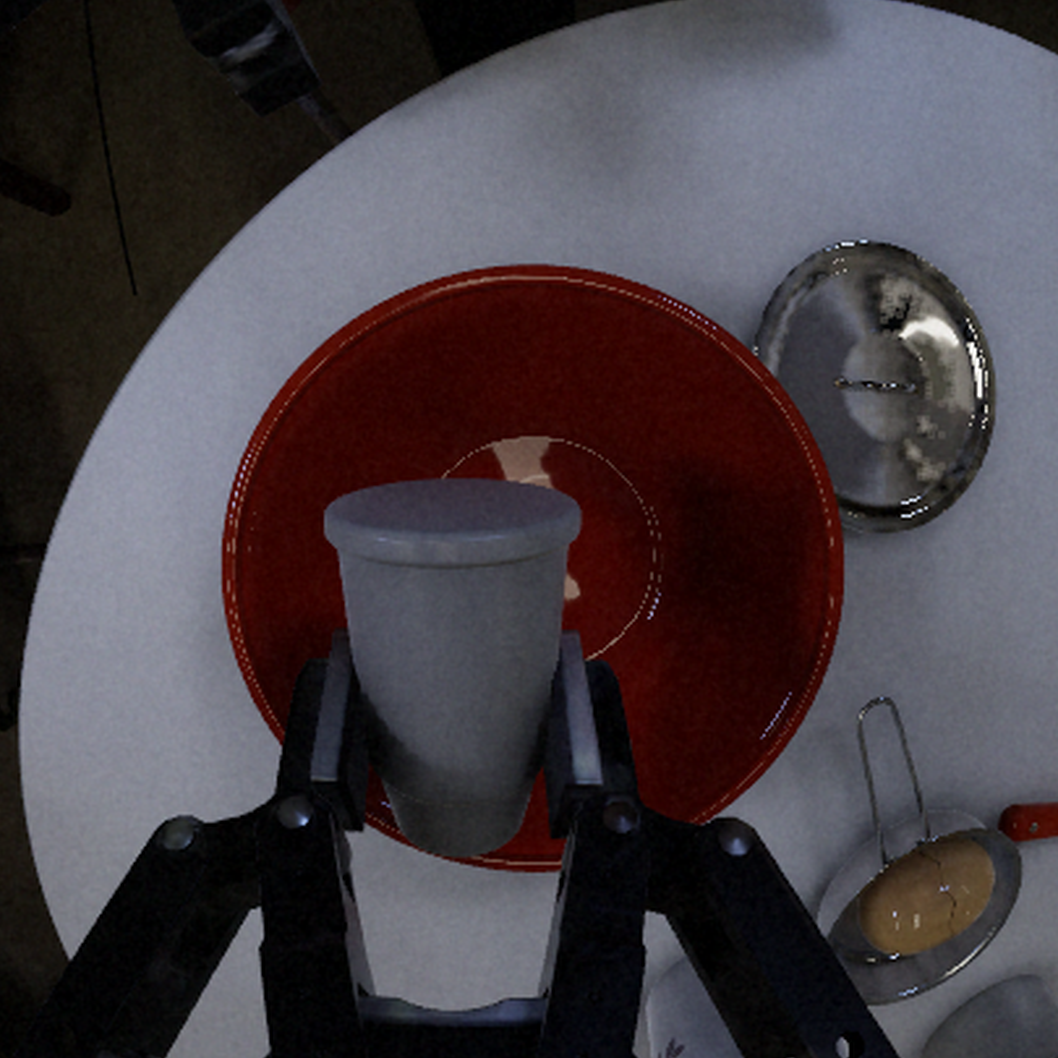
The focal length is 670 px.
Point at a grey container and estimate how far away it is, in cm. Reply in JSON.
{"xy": [432, 570], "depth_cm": 10.2}
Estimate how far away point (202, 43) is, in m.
0.121
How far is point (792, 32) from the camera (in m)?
0.163
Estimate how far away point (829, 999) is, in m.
0.074
